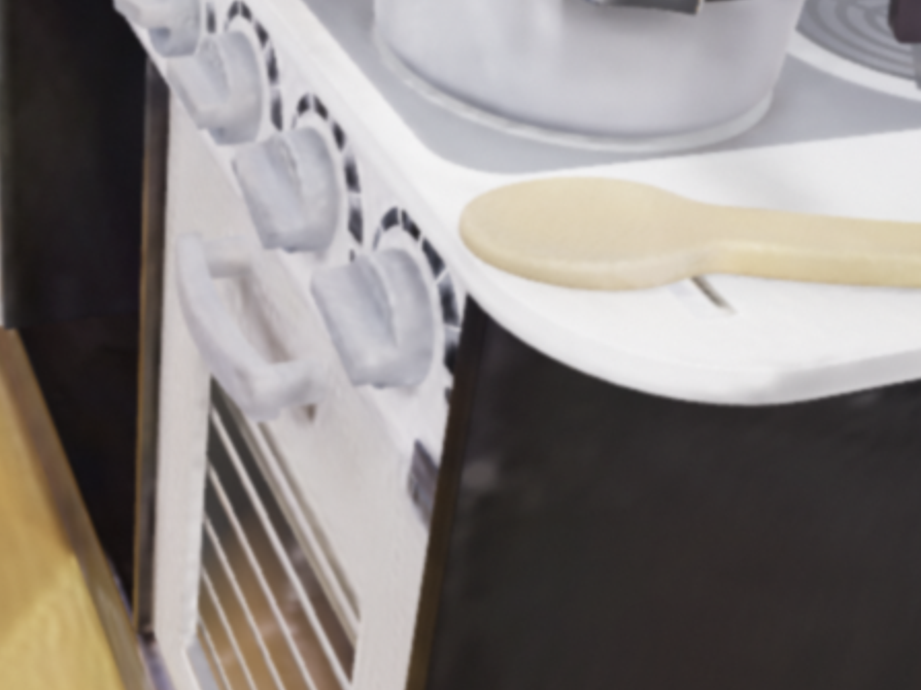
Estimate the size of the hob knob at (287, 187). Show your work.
Real size: about 4.0 cm
Edge pixels: (272, 134), (307, 251)
Size in pixels = sqrt((307 - 272)^2 + (251 - 134)^2) = 122 px
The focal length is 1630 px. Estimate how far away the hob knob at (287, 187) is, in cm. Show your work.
Depth = focal length * real size / size in pixels = 1630 * 4.0 / 122 = 53.4 cm
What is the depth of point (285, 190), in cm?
50.0
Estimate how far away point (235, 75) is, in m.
0.54
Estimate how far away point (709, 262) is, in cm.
38.0
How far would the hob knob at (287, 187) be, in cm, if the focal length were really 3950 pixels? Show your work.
Depth = focal length * real size / size in pixels = 3950 * 4.0 / 122 = 129.5 cm
